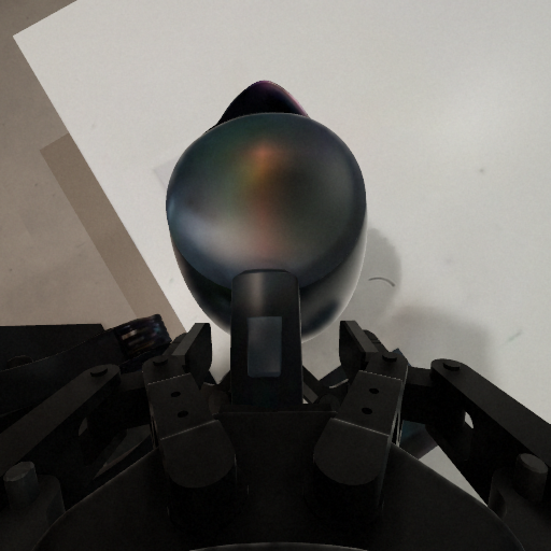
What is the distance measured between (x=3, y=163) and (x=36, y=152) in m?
0.142

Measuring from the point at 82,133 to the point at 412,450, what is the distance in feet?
2.137

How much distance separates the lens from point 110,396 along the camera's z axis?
9.8 centimetres

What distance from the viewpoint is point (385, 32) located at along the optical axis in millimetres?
478

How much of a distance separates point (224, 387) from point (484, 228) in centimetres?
43.2

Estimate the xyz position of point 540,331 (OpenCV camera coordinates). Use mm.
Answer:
(357, 76, 408)

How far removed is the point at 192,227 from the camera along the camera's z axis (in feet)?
0.532

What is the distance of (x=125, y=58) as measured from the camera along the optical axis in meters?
0.482

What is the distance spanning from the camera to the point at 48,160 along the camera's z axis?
128.0 cm

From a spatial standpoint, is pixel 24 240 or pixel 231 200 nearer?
pixel 231 200

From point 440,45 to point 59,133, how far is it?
4.789 feet

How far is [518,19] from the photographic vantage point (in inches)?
18.73

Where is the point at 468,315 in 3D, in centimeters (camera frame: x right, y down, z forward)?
(26.3, 5.5, 41.4)

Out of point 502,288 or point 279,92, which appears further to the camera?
point 502,288

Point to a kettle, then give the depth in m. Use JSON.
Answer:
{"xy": [240, 197], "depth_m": 0.159}

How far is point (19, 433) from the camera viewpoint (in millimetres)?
74

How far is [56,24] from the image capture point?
0.493m

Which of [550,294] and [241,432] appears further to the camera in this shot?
[550,294]
